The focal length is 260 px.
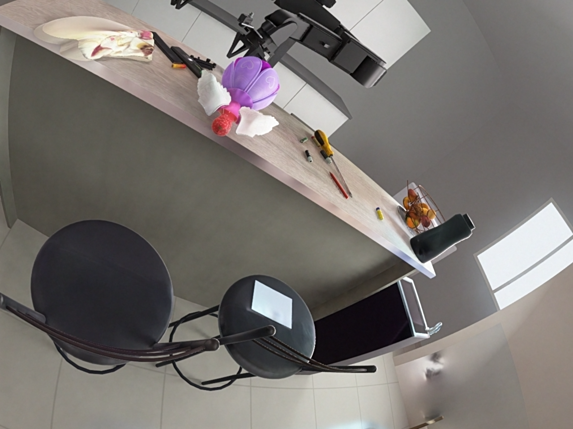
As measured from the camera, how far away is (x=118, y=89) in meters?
0.510

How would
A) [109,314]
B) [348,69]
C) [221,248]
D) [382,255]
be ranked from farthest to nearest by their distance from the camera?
1. [382,255]
2. [221,248]
3. [348,69]
4. [109,314]

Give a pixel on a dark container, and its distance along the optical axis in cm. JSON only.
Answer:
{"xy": [421, 246], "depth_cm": 89.9}

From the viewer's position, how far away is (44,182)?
0.692 metres

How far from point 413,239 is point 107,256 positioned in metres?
0.996

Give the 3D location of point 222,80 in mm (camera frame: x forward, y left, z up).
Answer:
(540, 146, 306)

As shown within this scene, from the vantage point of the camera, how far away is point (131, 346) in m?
0.423

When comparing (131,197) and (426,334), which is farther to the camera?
(426,334)

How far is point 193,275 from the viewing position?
1.107 m

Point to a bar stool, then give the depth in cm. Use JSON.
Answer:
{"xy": [86, 273], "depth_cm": 42.8}

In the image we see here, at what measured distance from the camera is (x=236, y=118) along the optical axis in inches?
19.94

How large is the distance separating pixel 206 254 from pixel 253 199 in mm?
357

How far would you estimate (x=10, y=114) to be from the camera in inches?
18.75

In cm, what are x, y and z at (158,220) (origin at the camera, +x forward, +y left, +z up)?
(85.0, 44.7, -2.1)

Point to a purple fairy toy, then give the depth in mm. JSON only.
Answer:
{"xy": [246, 77], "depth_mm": 513}

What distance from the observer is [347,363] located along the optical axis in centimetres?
128.6

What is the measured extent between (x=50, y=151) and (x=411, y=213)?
4.504 feet

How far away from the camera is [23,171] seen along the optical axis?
0.643 m

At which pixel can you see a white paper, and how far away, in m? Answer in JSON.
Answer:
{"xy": [261, 303], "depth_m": 0.709}

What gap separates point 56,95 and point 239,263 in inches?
34.92

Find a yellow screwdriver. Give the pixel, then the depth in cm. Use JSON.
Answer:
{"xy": [324, 142], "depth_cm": 83.3}

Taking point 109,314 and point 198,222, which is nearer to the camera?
point 109,314
